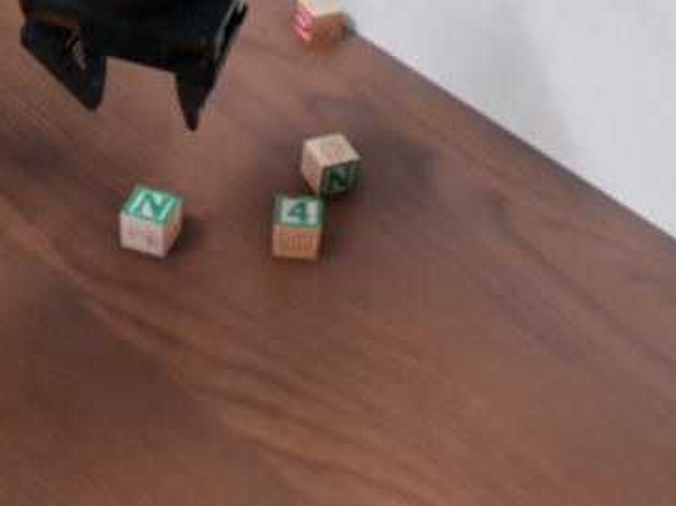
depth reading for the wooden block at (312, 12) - 88.9 centimetres.
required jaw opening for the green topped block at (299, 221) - 3.0 centimetres.
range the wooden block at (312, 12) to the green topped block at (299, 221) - 24.8 centimetres.
